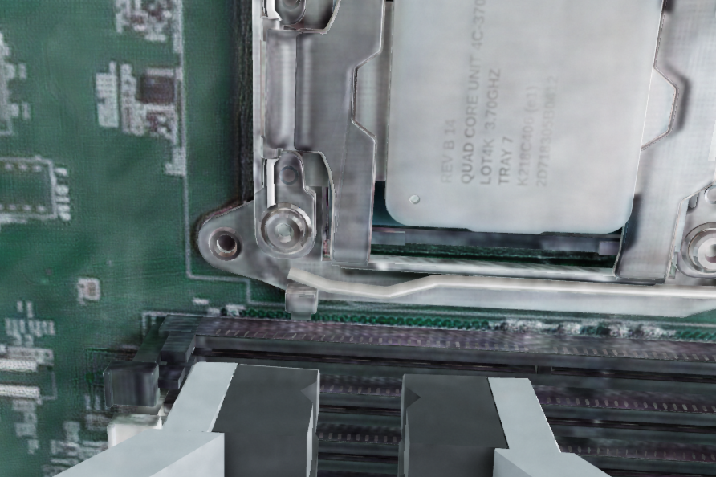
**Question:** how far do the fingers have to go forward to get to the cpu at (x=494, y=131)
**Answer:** That'd be 1.2 inches.

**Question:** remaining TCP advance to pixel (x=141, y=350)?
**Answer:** 1.2 inches forward.

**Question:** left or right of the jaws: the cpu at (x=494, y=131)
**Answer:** Right, that's it.

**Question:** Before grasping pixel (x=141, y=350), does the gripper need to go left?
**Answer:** Yes

